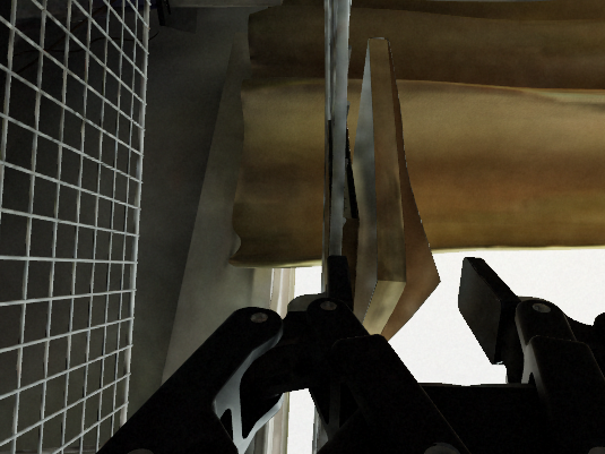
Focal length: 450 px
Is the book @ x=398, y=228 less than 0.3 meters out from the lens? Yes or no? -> yes
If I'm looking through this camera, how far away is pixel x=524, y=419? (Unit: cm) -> approximately 8.2 centimeters
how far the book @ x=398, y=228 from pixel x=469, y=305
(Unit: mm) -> approximately 39 millimeters
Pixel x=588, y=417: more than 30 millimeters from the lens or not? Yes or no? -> yes
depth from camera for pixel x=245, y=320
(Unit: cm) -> approximately 11.3 centimeters
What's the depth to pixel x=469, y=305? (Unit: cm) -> approximately 15.3 centimeters
